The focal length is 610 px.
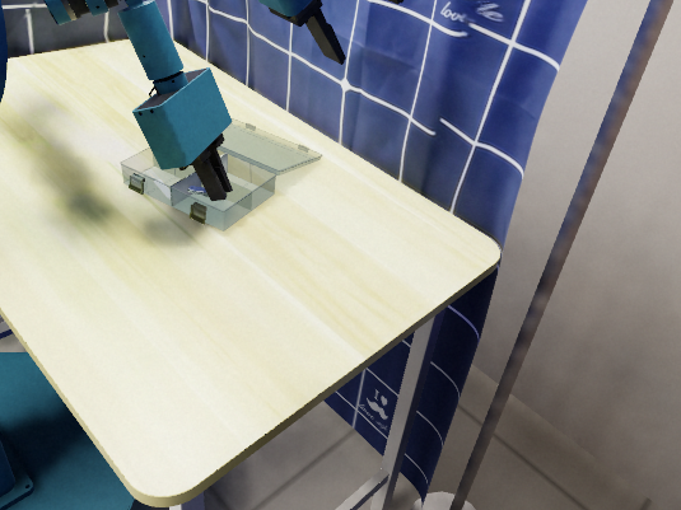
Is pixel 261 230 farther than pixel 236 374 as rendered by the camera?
Yes

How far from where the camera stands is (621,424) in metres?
1.42

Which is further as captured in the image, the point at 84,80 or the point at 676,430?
the point at 676,430

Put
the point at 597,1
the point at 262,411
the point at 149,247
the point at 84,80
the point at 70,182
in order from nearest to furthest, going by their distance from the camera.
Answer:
the point at 262,411
the point at 149,247
the point at 70,182
the point at 597,1
the point at 84,80

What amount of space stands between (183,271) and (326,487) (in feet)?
2.60

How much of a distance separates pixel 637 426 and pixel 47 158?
1330mm

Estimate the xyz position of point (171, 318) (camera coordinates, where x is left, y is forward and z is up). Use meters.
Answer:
(0.198, 0.739, -0.074)

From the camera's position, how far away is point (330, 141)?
1112mm

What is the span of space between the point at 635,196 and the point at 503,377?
47.8cm

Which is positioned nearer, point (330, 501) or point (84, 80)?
point (84, 80)

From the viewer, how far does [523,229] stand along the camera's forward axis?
4.609 feet

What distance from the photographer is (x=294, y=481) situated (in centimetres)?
140.2

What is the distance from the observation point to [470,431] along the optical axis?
1544 mm

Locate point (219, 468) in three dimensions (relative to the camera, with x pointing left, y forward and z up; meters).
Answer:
(0.113, 0.598, -0.202)

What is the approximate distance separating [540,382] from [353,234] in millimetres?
894

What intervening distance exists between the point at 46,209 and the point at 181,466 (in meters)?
0.46

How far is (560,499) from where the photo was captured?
1.42 metres

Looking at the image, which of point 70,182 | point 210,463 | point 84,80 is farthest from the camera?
point 84,80

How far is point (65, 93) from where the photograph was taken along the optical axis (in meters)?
1.14

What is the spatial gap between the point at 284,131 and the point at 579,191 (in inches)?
22.18

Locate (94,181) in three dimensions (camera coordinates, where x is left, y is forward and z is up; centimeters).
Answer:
(36.8, 93.8, 11.2)

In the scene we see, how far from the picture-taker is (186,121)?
0.79 metres

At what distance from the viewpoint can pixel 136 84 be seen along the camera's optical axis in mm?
1204
